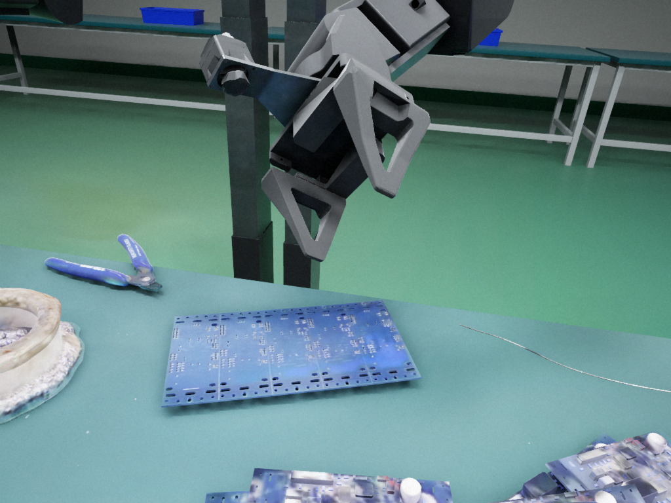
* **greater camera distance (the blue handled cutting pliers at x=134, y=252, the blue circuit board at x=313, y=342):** The blue handled cutting pliers
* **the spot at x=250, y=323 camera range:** 0.41 metres
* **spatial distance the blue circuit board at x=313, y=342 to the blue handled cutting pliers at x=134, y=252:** 0.24 metres
